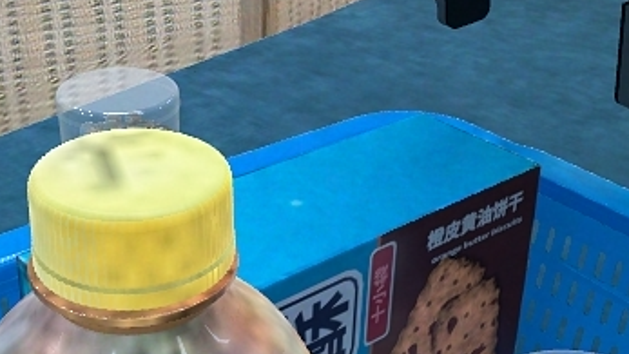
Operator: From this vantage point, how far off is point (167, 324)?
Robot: 14.1 cm
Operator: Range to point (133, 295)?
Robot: 13.5 cm
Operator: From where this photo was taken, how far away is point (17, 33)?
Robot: 113.8 cm
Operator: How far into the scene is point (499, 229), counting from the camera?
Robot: 32.6 cm
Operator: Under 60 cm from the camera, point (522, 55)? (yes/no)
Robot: No
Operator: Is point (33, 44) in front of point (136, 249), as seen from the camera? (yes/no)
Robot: No
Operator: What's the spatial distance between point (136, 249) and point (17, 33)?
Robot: 107.3 cm
